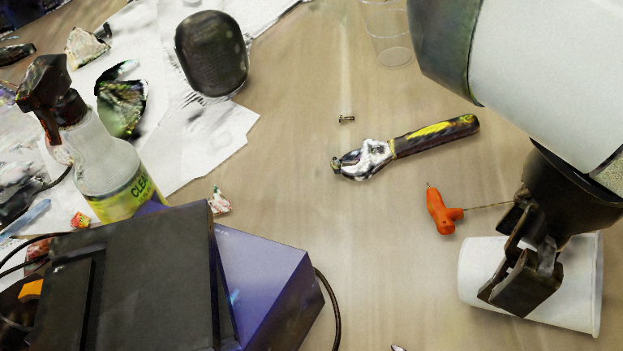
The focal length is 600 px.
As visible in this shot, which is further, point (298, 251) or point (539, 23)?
point (298, 251)

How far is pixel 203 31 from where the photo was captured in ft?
2.578

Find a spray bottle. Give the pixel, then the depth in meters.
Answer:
(96,178), 0.576 meters

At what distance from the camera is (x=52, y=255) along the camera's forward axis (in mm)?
530

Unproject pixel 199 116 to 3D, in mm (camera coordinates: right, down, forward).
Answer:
(-156, -82, 837)

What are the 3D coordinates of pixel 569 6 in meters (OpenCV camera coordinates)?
(0.095, -0.062, 0.222)

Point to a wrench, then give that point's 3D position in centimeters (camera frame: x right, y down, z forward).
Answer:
(436, 132), at (14.4, -4.9, 69.5)

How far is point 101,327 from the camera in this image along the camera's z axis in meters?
0.464

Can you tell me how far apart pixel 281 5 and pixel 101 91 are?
0.334m

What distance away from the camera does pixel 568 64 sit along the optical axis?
0.743ft

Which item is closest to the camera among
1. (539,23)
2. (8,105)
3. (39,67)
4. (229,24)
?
(539,23)

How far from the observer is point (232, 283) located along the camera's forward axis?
1.700 ft

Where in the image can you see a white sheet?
(199, 152)

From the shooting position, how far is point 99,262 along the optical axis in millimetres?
523

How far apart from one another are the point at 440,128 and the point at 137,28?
0.615 metres

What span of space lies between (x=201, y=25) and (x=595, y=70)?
64.0 cm

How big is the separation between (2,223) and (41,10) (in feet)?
1.933

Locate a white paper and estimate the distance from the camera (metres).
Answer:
(44, 219), 0.751 metres

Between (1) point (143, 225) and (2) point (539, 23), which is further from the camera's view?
(1) point (143, 225)

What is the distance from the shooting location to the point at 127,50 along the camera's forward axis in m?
1.010

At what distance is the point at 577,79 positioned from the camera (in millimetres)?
227
